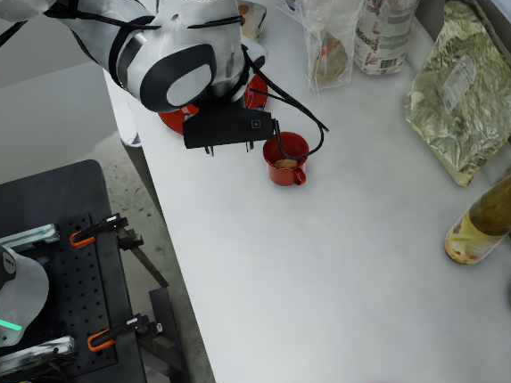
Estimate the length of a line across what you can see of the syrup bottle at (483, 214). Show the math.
True size ≈ 7.4 cm
Edge pixels: (472, 203), (505, 236)
Size in the image = √((505 − 472)² + (236 − 203)²) = 47 px
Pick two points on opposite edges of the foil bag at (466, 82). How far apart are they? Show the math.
True size ≈ 23.0 cm
Edge pixels: (413, 126), (507, 50)
Size in the image = √((507 − 413)² + (126 − 50)²) = 121 px
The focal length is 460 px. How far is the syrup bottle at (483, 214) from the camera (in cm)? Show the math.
Depth = focal length × true size ÷ size in the image = 460 × 7.4 ÷ 47 = 72.4 cm
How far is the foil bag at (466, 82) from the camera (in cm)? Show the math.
Depth = focal length × true size ÷ size in the image = 460 × 23.0 ÷ 121 = 87.4 cm
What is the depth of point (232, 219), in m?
0.932
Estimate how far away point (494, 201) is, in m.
0.697
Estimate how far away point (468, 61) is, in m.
0.835
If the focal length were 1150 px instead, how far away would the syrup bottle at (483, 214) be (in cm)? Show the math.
Depth = focal length × true size ÷ size in the image = 1150 × 7.4 ÷ 47 = 181.1 cm
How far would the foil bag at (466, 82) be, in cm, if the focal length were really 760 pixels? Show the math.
Depth = focal length × true size ÷ size in the image = 760 × 23.0 ÷ 121 = 144.5 cm
